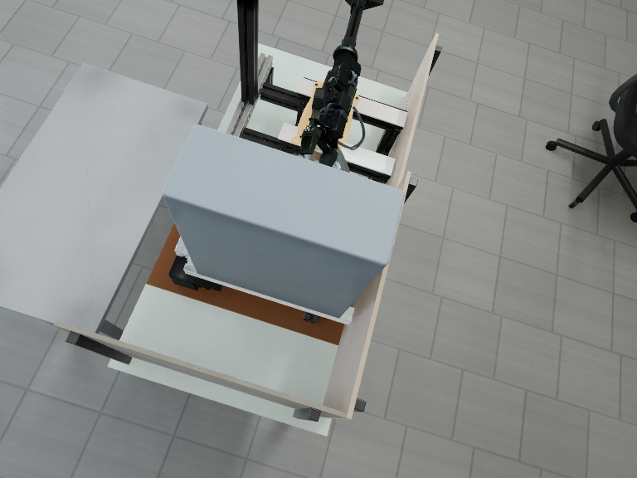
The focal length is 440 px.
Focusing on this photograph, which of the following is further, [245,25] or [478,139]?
[478,139]

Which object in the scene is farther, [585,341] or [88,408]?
[585,341]

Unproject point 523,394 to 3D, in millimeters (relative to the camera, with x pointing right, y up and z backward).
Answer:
(932, -706, -2017)

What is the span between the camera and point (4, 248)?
3.929ft

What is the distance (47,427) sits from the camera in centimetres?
172.7

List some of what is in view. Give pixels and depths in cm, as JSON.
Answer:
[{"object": "washing machine", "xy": [291, 215], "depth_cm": 71.2}]

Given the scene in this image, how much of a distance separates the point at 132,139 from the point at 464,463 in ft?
5.93

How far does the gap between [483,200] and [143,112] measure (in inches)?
68.49

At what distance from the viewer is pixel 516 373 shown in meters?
2.05

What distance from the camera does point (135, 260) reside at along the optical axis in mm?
2007

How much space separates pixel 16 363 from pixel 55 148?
1007 mm

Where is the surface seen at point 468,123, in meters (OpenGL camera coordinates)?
(0.857, 0.662, -2.541)

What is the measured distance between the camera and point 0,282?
3.822ft

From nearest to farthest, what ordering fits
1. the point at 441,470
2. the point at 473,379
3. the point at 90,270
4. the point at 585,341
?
the point at 90,270
the point at 441,470
the point at 473,379
the point at 585,341

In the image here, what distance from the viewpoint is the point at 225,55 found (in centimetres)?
249.1

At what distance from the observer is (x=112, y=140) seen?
1356mm

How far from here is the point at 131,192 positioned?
4.277 feet

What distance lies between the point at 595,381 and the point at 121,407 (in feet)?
6.94
